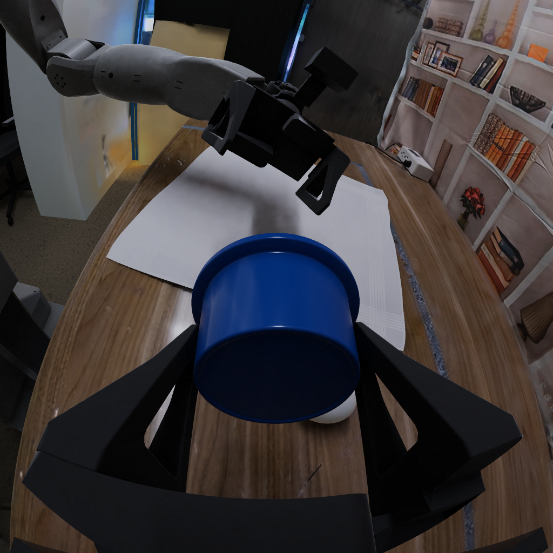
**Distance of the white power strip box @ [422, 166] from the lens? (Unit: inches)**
Approximately 27.8 in

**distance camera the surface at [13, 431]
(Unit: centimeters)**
Approximately 63.4 cm

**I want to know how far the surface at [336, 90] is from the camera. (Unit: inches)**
Approximately 8.8 in

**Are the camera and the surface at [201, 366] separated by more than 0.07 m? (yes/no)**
Yes

